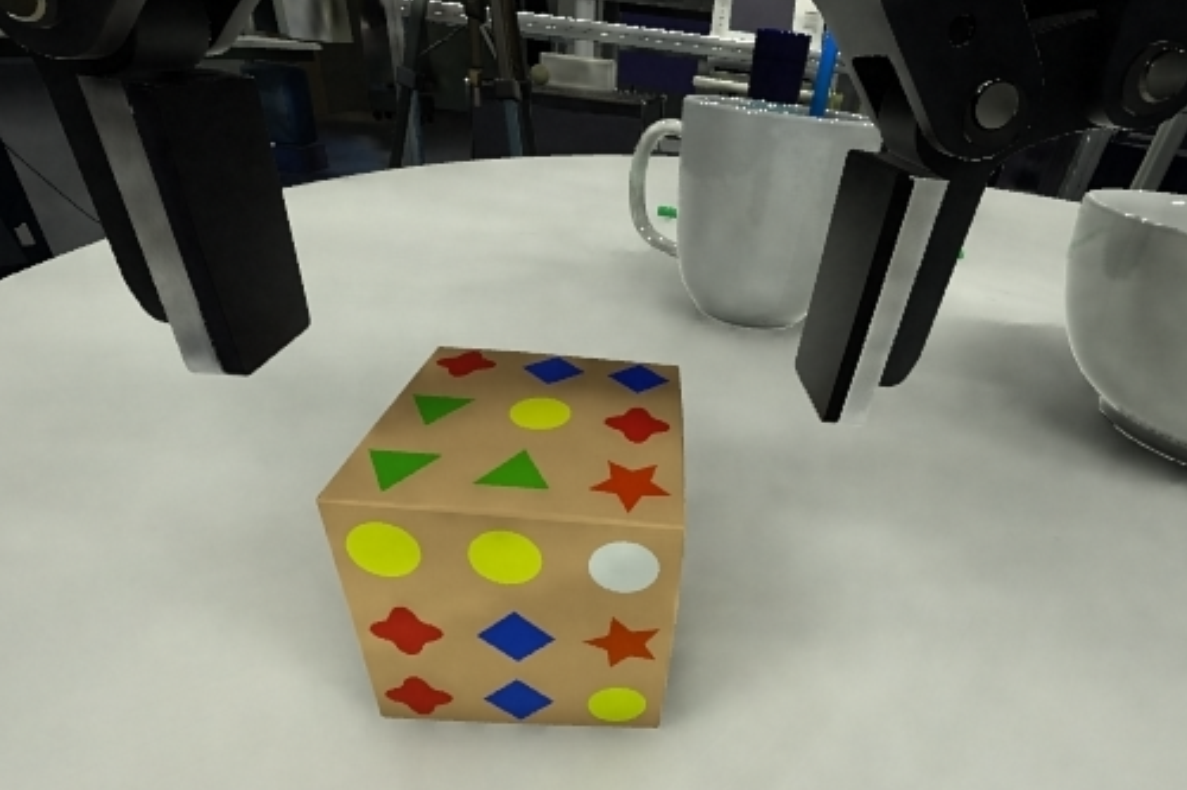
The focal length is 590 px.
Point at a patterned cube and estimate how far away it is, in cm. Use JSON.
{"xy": [551, 504], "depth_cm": 8.7}
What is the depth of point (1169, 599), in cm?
16.4
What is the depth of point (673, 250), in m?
0.325
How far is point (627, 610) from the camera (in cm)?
9.6
